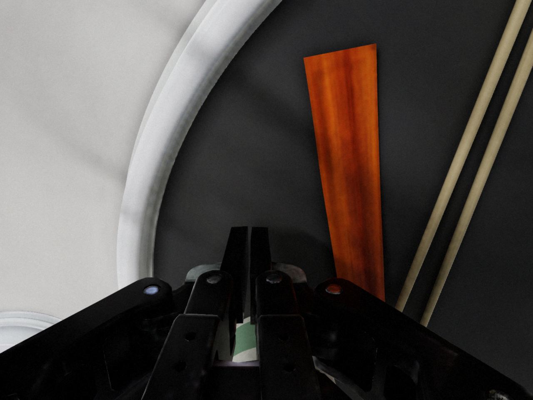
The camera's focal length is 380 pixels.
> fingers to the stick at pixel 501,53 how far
approximately 12.3 cm
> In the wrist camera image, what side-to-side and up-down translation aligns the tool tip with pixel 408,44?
6.1 cm to the right and 8.1 cm up
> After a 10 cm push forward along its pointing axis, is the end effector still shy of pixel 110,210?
no
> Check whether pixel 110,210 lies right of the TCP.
no
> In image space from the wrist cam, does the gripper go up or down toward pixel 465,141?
up
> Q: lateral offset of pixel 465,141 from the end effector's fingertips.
9.0 cm to the right
